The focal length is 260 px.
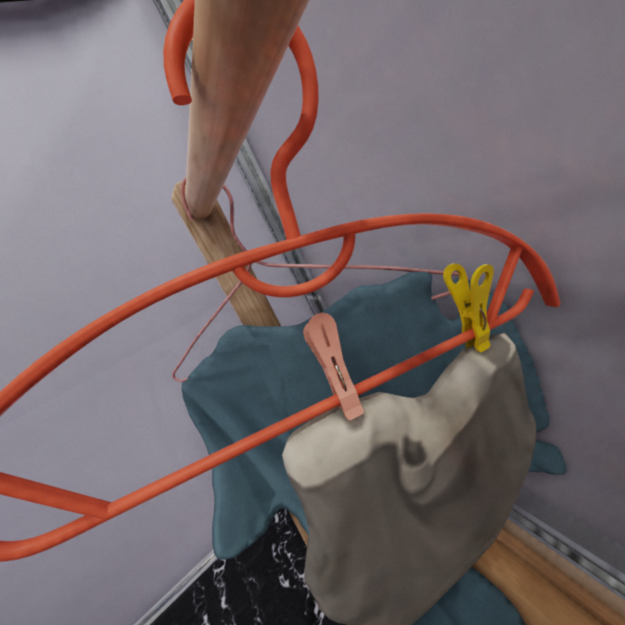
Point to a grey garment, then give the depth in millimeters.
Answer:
(402, 467), 170 millimeters

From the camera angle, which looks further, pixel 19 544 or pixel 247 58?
pixel 19 544

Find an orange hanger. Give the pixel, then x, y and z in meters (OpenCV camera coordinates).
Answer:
[534,266], at (0.163, -0.033, 0.186)

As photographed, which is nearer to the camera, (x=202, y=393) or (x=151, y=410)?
(x=202, y=393)

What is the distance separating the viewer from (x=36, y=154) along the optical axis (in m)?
0.406

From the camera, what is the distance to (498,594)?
292 millimetres

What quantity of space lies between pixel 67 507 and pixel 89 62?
62.6cm

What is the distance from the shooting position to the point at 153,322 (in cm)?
50.0

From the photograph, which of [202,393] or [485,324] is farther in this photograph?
[202,393]

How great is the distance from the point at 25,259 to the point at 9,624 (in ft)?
1.914

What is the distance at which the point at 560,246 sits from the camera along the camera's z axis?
0.670 feet

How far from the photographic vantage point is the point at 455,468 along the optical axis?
195 millimetres

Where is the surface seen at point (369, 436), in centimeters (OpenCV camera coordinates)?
(3.4, 7.4, 15.0)

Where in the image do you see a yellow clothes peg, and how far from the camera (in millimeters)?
(474,318), 170 millimeters

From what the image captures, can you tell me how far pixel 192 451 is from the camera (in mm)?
532

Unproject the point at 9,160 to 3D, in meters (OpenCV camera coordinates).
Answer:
(-0.448, -0.224, 0.393)

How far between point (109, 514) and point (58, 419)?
0.481 metres

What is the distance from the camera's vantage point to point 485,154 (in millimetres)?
212

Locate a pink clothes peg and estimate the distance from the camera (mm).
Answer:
(314, 332), 148 mm

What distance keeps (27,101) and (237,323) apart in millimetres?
464

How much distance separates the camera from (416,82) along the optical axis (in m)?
0.224
